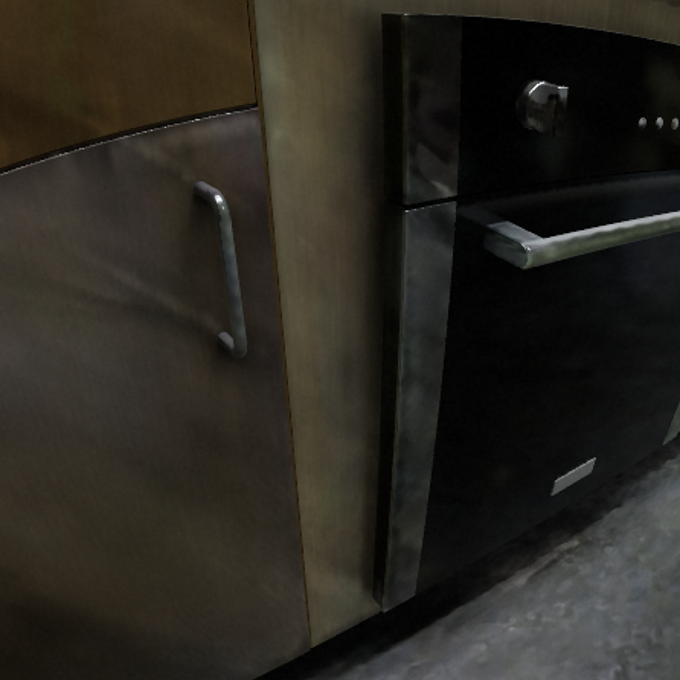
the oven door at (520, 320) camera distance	52cm
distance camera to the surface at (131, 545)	43cm
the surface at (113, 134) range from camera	30cm
